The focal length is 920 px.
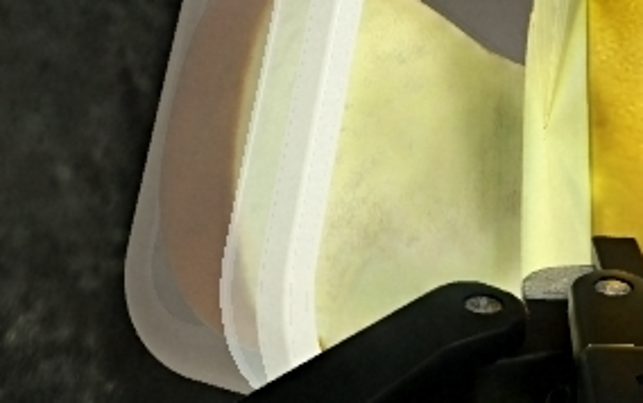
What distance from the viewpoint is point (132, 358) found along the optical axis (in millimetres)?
210

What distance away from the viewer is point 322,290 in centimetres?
22.0

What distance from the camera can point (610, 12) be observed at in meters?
0.153

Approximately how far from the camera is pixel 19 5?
0.623ft

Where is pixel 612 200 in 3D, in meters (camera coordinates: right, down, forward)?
(0.047, 0.000, 0.145)

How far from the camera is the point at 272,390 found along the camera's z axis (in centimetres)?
10.3

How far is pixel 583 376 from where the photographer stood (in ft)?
0.337

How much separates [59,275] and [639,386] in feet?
0.440

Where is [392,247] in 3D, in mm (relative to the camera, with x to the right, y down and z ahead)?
(19, 12, 240)

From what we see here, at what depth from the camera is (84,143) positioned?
0.658 feet

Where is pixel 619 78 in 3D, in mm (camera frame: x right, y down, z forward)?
(50, -21, 150)

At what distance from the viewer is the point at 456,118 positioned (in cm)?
26.1

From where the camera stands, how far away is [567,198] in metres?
0.173
